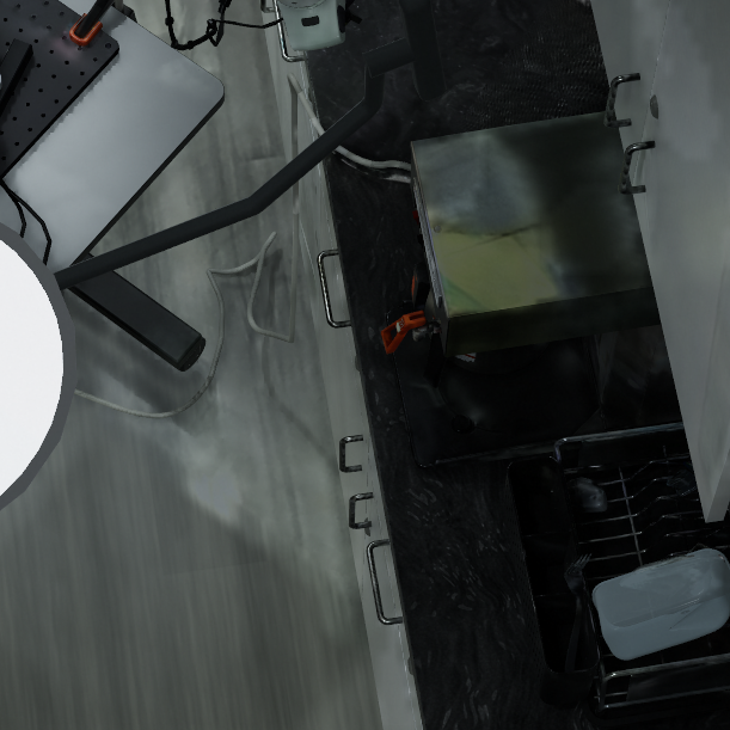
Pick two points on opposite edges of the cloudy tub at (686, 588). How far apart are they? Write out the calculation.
Actual span ≈ 9.2 cm
Opposite edges: (656, 565), (681, 643)
Span in pixels = √((681 - 656)² + (643 - 565)²) = 82 px
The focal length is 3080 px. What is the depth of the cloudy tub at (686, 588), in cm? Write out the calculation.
Distance from the camera = focal length × actual span / span in pixels = 3080 × 9.2 / 82 = 345.6 cm
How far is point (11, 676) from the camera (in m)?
4.405
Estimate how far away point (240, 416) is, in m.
4.585
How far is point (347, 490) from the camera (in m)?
4.359
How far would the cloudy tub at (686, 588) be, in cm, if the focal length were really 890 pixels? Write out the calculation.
Distance from the camera = focal length × actual span / span in pixels = 890 × 9.2 / 82 = 99.9 cm
